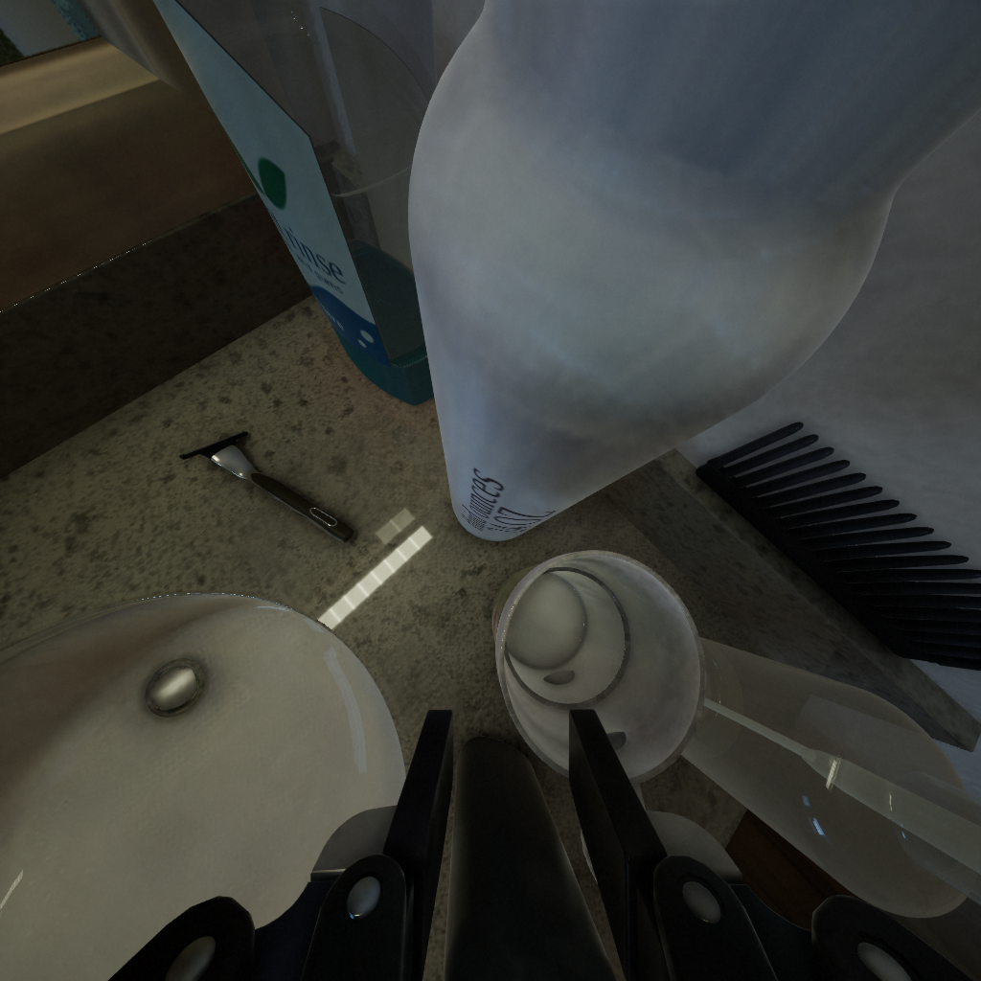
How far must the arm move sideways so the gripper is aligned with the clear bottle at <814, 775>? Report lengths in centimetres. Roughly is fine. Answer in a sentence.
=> Laterally, the clear bottle at <814, 775> lies away from the gripper tips by 12 centimetres to the right.
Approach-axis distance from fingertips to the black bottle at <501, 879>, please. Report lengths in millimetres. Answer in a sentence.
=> The black bottle at <501, 879> lies ahead of the gripper tips, along the gripper axis, by 26 millimetres.
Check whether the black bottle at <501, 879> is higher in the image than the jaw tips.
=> No.
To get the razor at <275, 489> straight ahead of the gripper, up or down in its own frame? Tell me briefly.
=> It's up in the gripper's frame.
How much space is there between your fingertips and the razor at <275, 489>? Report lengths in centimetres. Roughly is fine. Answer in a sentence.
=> From the end effector fingertips to the razor at <275, 489> it is 23 centimetres.
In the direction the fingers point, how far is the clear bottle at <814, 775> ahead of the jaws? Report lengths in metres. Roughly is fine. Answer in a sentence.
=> Along where the gripper points, the separation between its tips and the clear bottle at <814, 775> is 0.03 metres.
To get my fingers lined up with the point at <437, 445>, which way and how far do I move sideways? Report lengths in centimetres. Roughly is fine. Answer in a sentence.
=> Centering the tool tip on the point at <437, 445> calls for a sideways translation of 5 centimetres to the left.
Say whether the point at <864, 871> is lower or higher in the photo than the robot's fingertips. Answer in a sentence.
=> In the photo, the point at <864, 871> appears lower than the robot's fingertips.
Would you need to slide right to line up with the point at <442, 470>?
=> No.
